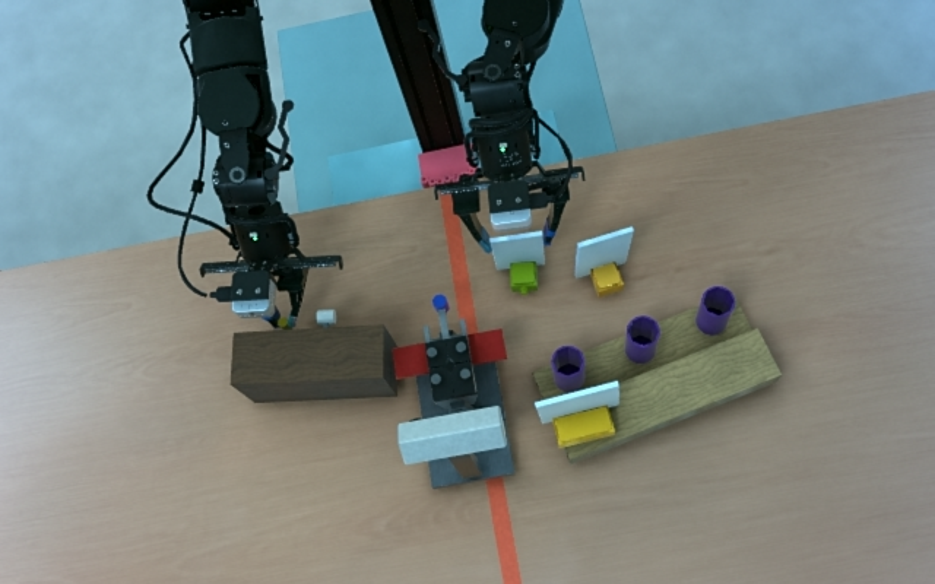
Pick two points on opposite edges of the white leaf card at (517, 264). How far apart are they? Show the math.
Physical span ~ 5.9 cm
Endpoints: (497, 267), (544, 261)
Span in pixels = sqrt((544 - 497)**2 + (267 - 261)**2) = 47 px
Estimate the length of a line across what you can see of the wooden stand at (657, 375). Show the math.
Physical span ~ 12.4 cm
Endpoints: (634, 318), (675, 421)
Span in pixels = sqrt((675 - 634)**2 + (421 - 318)**2) = 111 px
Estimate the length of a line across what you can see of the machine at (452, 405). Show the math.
Physical span ~ 21.6 cm
Endpoints: (444, 296), (458, 484)
Span in pixels = sqrt((458 - 444)**2 + (484 - 296)**2) = 189 px
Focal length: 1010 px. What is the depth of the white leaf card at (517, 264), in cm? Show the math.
Distance from the camera = focal length * physical span / span in pixels = 1010 * 5.9 / 47 = 126.8 cm
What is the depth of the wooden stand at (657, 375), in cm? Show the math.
Distance from the camera = focal length * physical span / span in pixels = 1010 * 12.4 / 111 = 112.8 cm
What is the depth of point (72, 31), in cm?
236.7
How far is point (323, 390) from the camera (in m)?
1.176
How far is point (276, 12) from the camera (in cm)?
231.8
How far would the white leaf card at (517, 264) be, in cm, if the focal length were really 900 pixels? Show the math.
Distance from the camera = focal length * physical span / span in pixels = 900 * 5.9 / 47 = 113.0 cm
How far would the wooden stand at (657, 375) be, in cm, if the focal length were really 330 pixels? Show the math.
Distance from the camera = focal length * physical span / span in pixels = 330 * 12.4 / 111 = 36.9 cm
